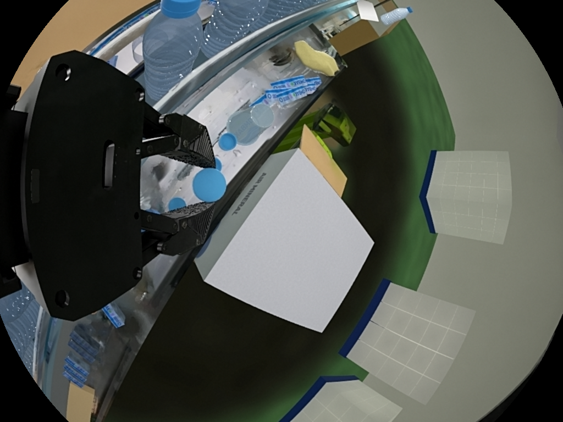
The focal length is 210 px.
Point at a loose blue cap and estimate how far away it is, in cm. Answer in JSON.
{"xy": [210, 184], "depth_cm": 18.3}
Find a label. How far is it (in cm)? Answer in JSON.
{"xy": [293, 83], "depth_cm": 43.0}
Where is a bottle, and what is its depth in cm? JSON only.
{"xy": [384, 18], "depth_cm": 63.1}
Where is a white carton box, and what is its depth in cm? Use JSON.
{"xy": [298, 228], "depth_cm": 34.6}
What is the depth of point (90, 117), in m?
0.04
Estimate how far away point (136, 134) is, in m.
0.06
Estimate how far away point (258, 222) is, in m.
0.30
